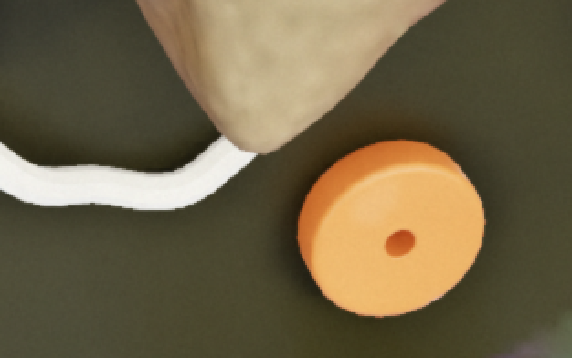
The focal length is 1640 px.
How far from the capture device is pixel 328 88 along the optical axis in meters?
0.227

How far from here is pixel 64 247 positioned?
1.011ft

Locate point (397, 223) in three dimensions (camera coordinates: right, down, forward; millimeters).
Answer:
(21, 8, 315)

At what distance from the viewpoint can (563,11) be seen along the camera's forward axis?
31.4 centimetres

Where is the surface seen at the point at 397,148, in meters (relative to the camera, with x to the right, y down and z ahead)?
(0.021, -0.006, 0.313)

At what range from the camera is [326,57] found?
0.223 m

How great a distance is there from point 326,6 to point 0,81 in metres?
0.087

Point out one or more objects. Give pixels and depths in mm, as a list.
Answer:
- orange disc (401, 249): 321 mm

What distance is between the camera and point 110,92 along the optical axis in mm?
293

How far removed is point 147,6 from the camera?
0.785 ft

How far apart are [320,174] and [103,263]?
45 mm

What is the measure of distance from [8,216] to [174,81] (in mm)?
40

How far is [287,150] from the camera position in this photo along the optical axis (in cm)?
31.2

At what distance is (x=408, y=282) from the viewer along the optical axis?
323 mm
